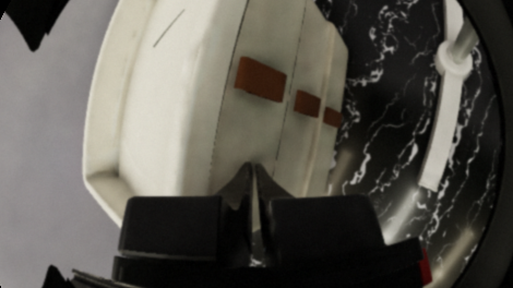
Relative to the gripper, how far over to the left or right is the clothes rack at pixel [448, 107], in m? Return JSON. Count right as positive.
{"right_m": 0.252}
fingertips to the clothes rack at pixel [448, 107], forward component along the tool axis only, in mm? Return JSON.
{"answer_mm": 67}
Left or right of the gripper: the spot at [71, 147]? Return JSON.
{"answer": "left"}
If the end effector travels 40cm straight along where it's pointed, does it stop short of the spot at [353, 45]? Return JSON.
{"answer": false}
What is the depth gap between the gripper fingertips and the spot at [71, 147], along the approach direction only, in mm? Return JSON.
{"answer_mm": 78}
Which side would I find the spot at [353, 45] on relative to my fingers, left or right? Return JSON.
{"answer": "right"}
